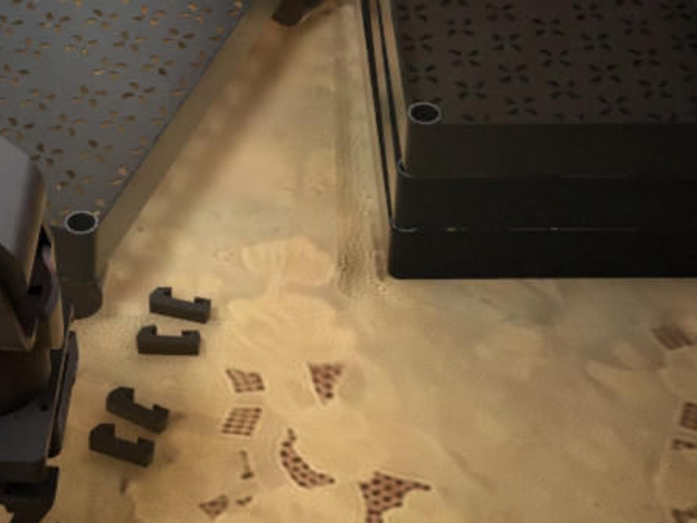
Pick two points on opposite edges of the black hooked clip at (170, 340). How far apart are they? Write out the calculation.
Physical span: about 3.4 cm
Opposite edges: (135, 339), (201, 341)
Span in pixels = sqrt((201 - 135)^2 + (341 - 339)^2) = 66 px
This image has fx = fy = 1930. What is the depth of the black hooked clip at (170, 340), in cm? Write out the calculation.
Depth = focal length * physical span / span in pixels = 1930 * 3.4 / 66 = 99.4 cm
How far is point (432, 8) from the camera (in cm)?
110.4
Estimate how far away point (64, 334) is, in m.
0.85
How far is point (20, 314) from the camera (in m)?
0.79
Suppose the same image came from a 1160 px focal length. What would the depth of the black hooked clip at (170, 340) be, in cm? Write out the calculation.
Depth = focal length * physical span / span in pixels = 1160 * 3.4 / 66 = 59.8 cm
